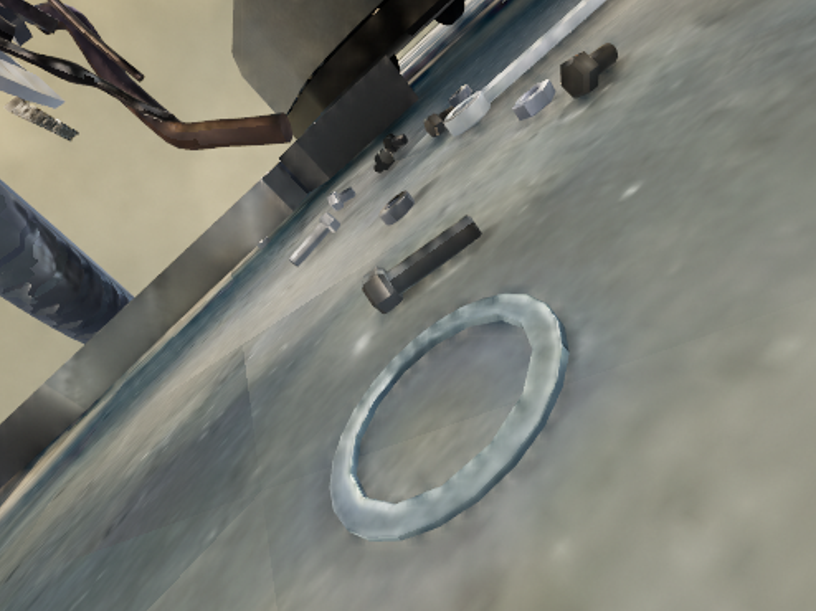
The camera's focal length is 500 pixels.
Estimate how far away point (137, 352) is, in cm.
46.7
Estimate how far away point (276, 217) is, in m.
0.48
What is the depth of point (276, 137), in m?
0.46
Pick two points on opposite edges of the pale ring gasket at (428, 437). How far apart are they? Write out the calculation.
Actual size ≈ 3.8 cm
Edges: (343, 523), (554, 312)
Size in the image = sqrt((554 - 343)^2 + (523 - 312)^2) = 298 px
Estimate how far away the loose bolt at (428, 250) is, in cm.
11.0
